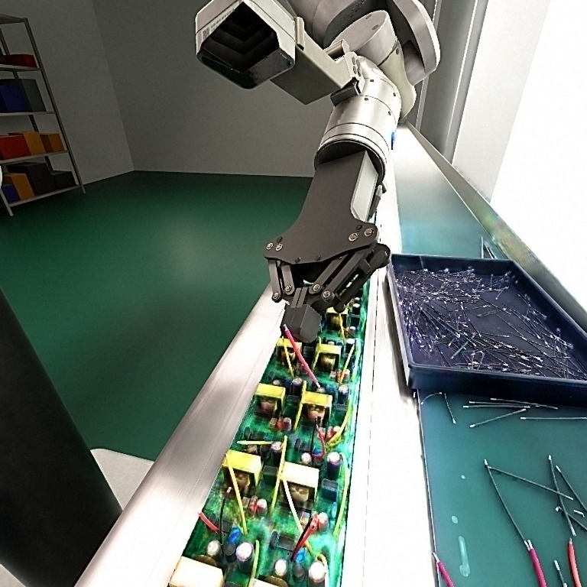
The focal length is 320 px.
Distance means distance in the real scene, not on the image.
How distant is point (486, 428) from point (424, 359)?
0.242 ft

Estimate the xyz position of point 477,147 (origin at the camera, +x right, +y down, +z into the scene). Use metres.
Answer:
(0.473, -0.376, 0.830)

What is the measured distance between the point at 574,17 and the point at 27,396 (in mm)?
946

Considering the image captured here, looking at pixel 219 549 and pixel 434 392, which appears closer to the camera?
pixel 219 549

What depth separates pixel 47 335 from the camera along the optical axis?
166.1cm

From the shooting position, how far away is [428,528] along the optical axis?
200 millimetres

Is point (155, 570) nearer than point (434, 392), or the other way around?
point (155, 570)

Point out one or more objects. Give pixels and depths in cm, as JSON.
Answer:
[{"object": "dark tray", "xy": [538, 394], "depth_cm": 26.3}]

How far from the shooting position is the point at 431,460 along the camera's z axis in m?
0.23

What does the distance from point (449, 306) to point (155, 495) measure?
34.4 centimetres

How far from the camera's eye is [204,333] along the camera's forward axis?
5.436ft

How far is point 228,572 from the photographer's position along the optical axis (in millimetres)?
188

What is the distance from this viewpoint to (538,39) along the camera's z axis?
551mm

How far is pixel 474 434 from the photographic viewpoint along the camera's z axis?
0.24 m

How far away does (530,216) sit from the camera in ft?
2.34

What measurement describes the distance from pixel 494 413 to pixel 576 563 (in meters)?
0.10

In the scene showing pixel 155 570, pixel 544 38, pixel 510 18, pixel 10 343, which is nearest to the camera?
pixel 155 570

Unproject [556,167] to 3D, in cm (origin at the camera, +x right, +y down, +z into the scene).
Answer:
(54.0, -25.8, 66.2)
